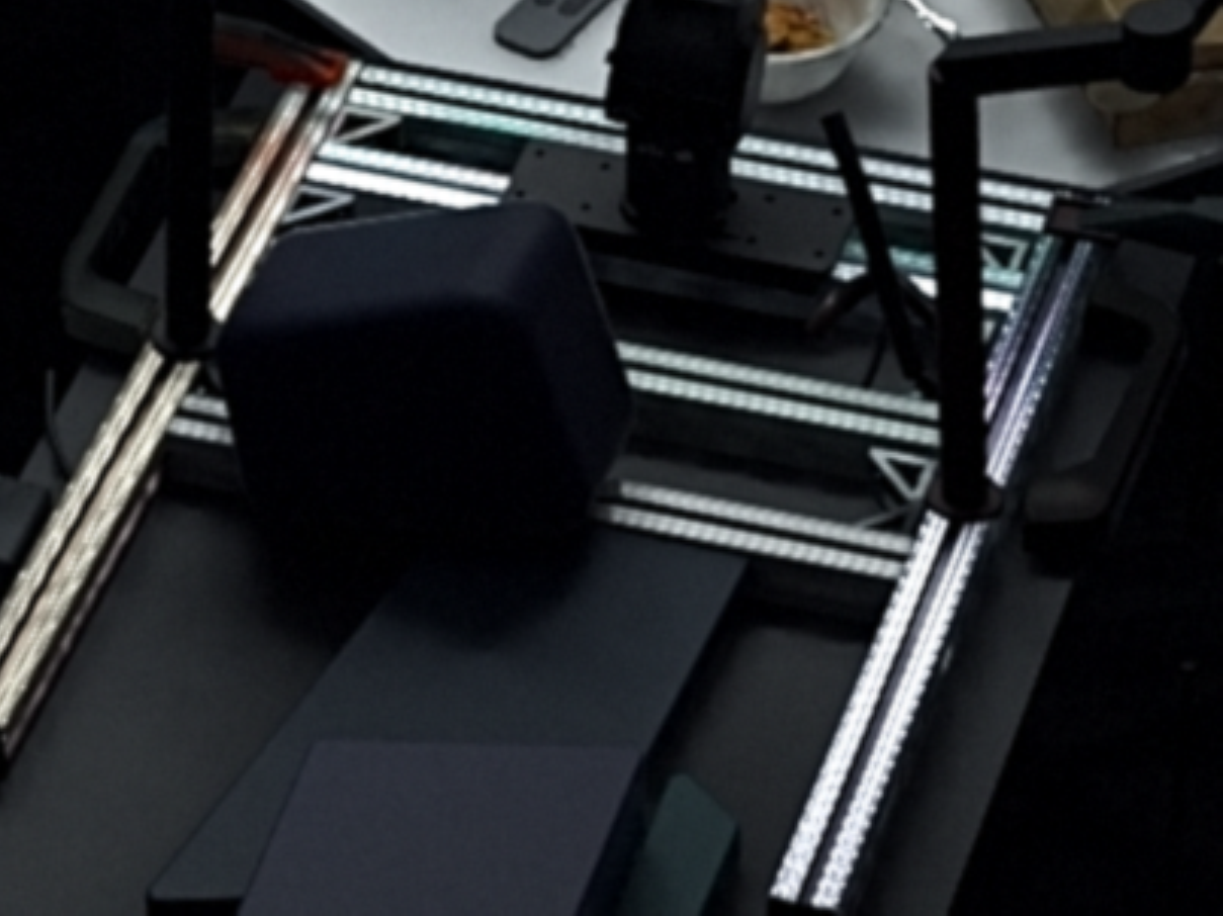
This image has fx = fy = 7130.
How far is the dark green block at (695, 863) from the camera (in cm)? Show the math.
Real span ≈ 5.0 cm
Edges: (643, 841), (731, 878)
Span in the image = √((731 - 643)² + (878 - 841)²) = 95 px
Depth = focal length × real span / span in the image = 7130 × 5.0 / 95 = 375.3 cm
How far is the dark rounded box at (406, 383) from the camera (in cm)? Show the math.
Real span ≈ 22.0 cm
Edges: (225, 409), (618, 354)
Span in the image = √((618 - 225)² + (409 - 354)²) = 397 px
Depth = focal length × real span / span in the image = 7130 × 22.0 / 397 = 395.1 cm
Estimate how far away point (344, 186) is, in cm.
421.6
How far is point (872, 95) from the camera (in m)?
4.47
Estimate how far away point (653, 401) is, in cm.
405.0
